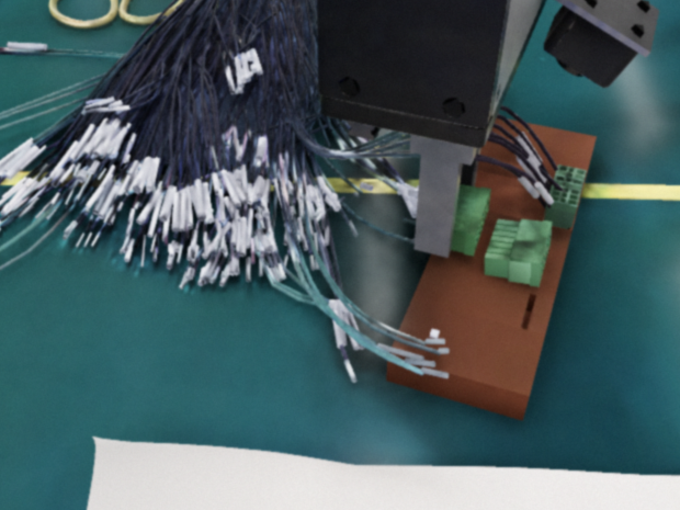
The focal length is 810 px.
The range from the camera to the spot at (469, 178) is 320 millimetres.
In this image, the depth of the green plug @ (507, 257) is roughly 309 millimetres.
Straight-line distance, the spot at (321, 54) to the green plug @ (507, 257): 138 millimetres.
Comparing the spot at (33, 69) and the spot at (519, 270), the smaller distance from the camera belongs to the spot at (519, 270).
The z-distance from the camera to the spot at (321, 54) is 200 millimetres.
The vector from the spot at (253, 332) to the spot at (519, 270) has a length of 104 millimetres.
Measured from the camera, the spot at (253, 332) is 315 millimetres away.
